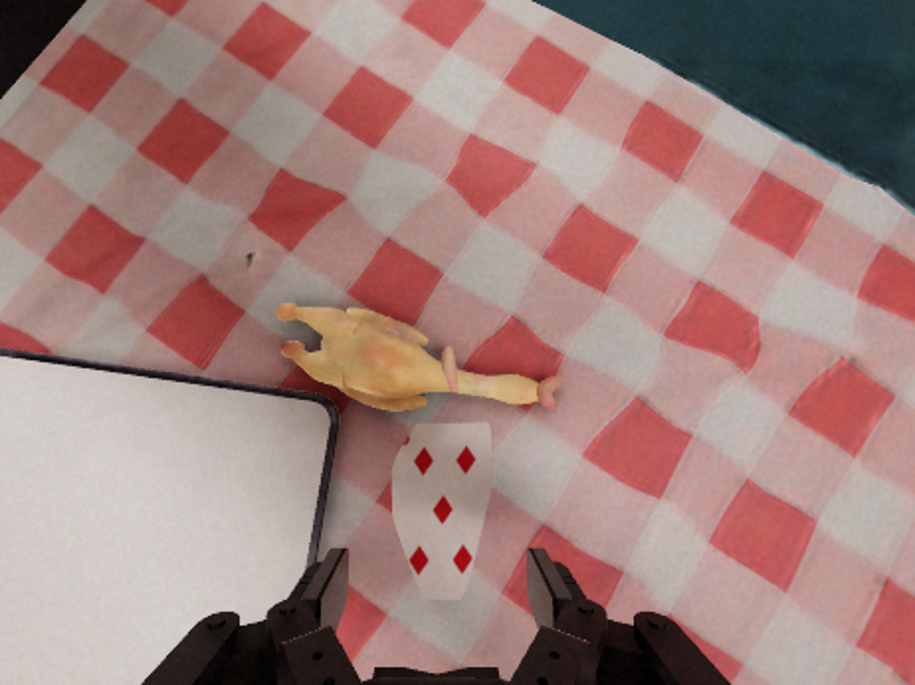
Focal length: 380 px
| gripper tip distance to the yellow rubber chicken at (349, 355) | 3.9 in |
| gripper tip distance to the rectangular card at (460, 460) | 2.2 in |
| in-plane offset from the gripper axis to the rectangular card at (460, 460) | 0.5 in to the right and 1.3 in up |
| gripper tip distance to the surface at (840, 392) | 9.4 in |
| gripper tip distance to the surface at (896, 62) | 15.8 in |
